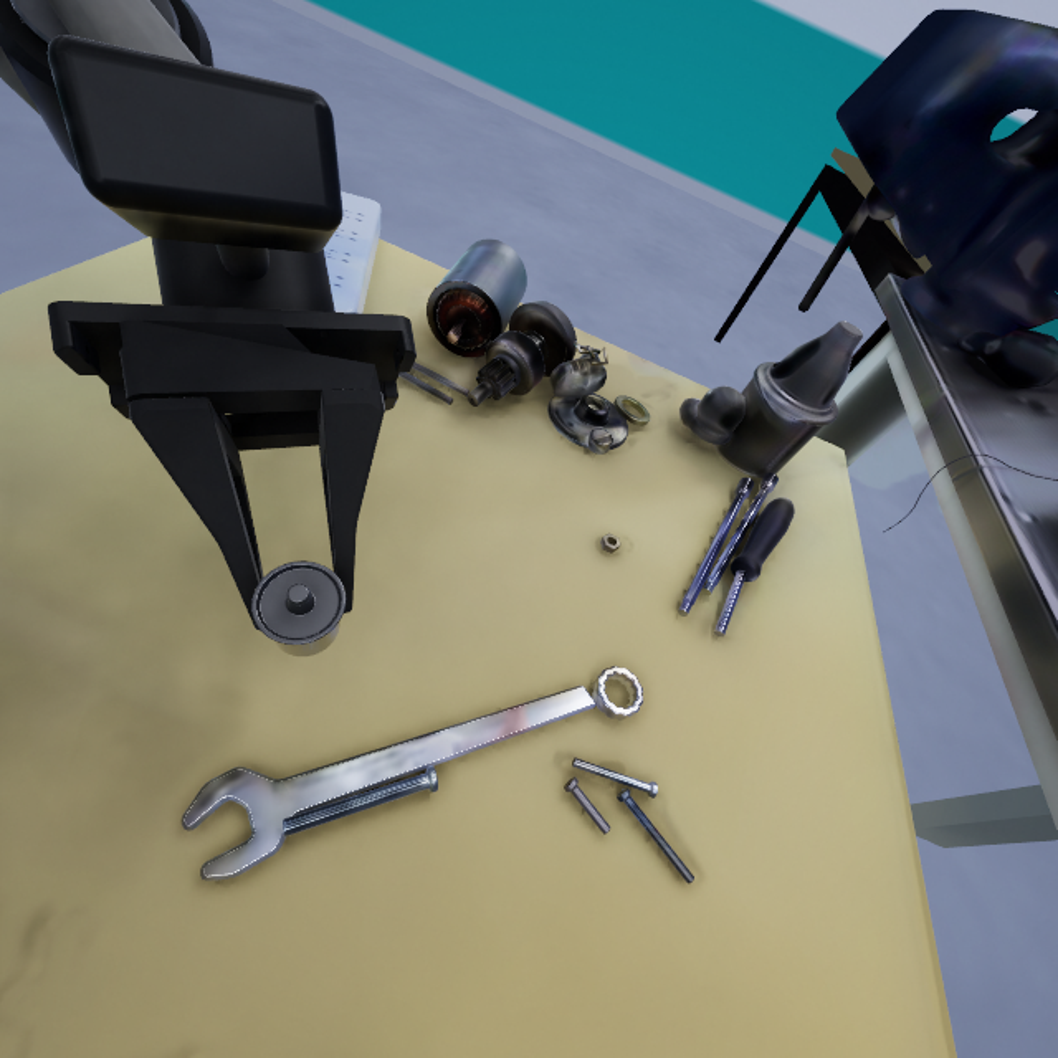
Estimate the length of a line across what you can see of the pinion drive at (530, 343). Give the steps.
Real size ≈ 8.9 cm
Edge pixels: (478, 383), (566, 317)
Apparent size = √((566 - 478)² + (383 - 317)²) = 110 px
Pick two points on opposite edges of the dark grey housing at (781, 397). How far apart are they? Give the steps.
Real size ≈ 7.7 cm
Edge pixels: (763, 362), (805, 444)
Apparent size = √((805 - 763)² + (444 - 362)²) = 92 px
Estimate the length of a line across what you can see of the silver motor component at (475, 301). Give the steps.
Real size ≈ 10.8 cm
Edge pixels: (441, 343), (516, 252)
Apparent size = √((516 - 441)² + (343 - 252)²) = 118 px
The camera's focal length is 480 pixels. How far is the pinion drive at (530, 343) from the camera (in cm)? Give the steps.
Depth = focal length · real size / apparent size = 480 · 8.9 / 110 = 38.8 cm
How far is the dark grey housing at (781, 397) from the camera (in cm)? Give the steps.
Depth = focal length · real size / apparent size = 480 · 7.7 / 92 = 40.2 cm
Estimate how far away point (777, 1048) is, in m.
0.195
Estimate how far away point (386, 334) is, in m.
0.170
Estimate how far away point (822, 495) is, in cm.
43.7
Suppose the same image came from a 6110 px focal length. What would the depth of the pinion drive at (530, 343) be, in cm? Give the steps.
Depth = focal length · real size / apparent size = 6110 · 8.9 / 110 = 494.4 cm
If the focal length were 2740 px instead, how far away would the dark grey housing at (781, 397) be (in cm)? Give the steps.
Depth = focal length · real size / apparent size = 2740 · 7.7 / 92 = 229.3 cm
